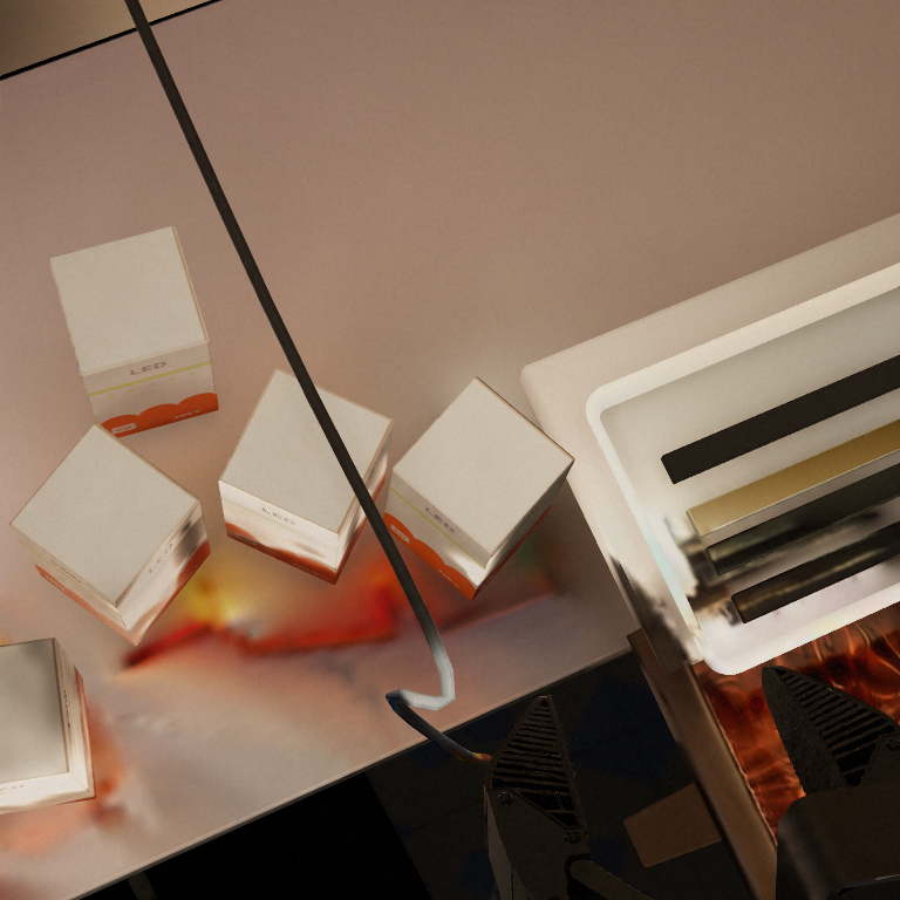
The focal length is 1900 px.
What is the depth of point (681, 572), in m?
0.739
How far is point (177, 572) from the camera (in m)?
0.737
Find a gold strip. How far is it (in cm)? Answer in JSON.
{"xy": [817, 470], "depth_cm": 75.0}
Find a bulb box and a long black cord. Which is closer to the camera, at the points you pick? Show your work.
Bulb box: at (151, 305), depth ≈ 70.8 cm
Long black cord: at (145, 32), depth ≈ 62.2 cm
Depths: 62.2 < 70.8
Closer to the camera: long black cord
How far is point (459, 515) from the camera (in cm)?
69.5
